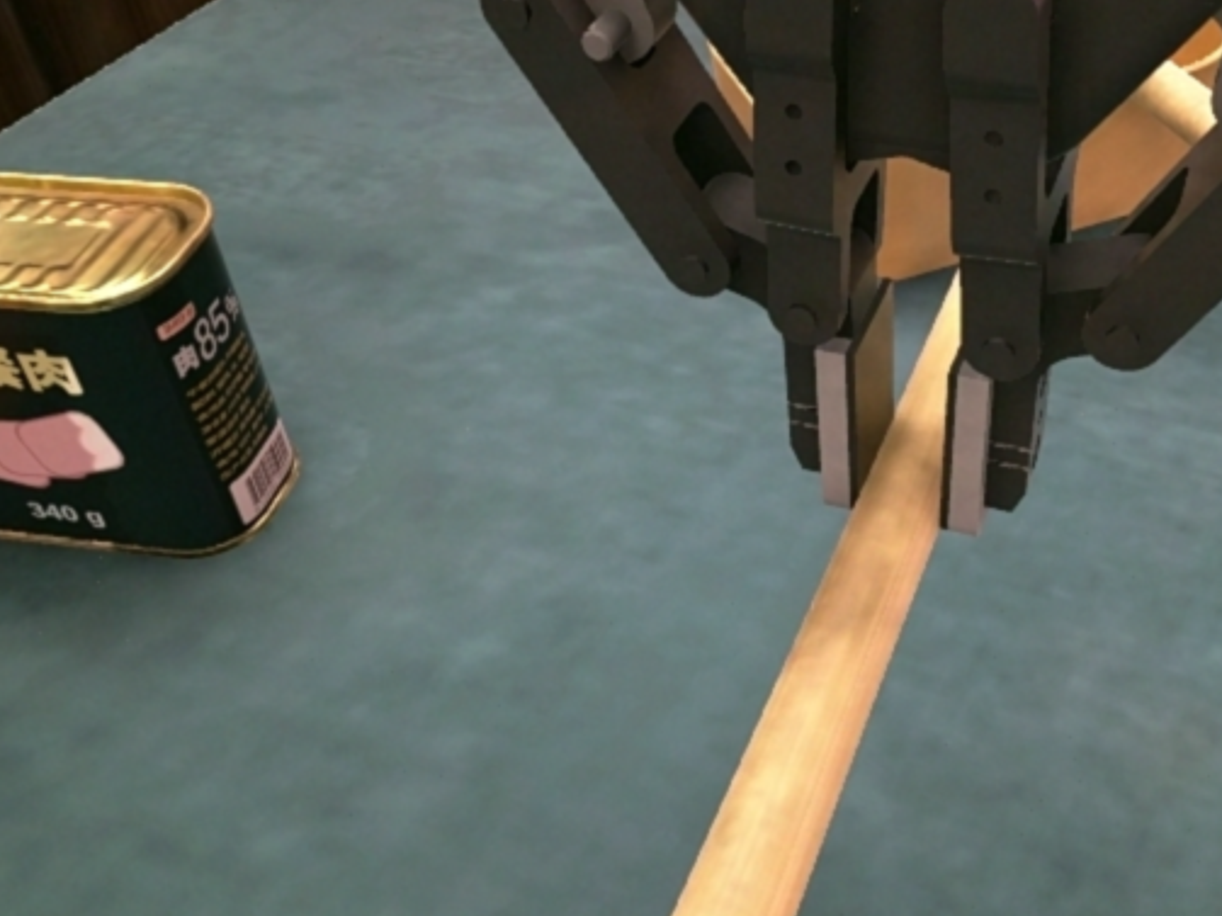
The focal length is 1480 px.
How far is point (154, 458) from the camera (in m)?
0.381
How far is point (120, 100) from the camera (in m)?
0.608
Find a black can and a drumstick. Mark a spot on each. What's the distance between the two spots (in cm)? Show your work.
Black can: at (81, 372), depth ≈ 36.4 cm
Drumstick: at (761, 878), depth ≈ 19.7 cm
Offset across the image ≈ 18.1 cm
Depth offset = 36.4 - 19.7 = 16.7 cm
Total distance = sqrt(offset across the image^2 + depth offset^2) = sqrt(18.1^2 + 16.7^2) = 24.6 cm
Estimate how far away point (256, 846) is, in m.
0.334
